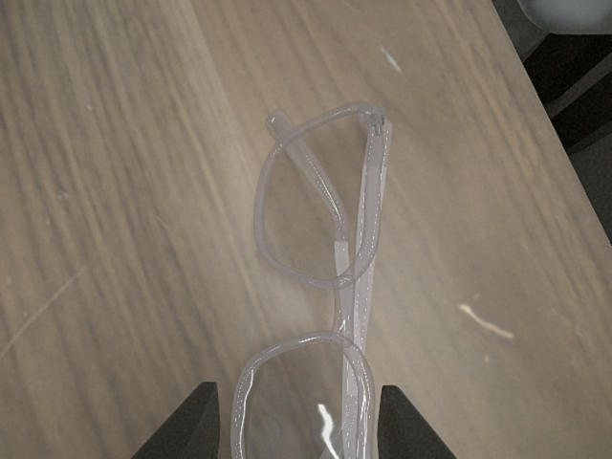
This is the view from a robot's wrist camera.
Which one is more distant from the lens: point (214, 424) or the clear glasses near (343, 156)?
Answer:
That would be the clear glasses near (343, 156).
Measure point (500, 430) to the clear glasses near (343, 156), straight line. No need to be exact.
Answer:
~11cm
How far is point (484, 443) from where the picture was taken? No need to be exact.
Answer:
About 18cm.
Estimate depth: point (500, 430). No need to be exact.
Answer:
Around 18cm.
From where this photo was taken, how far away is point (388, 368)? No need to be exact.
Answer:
It's roughly 18cm from the lens.
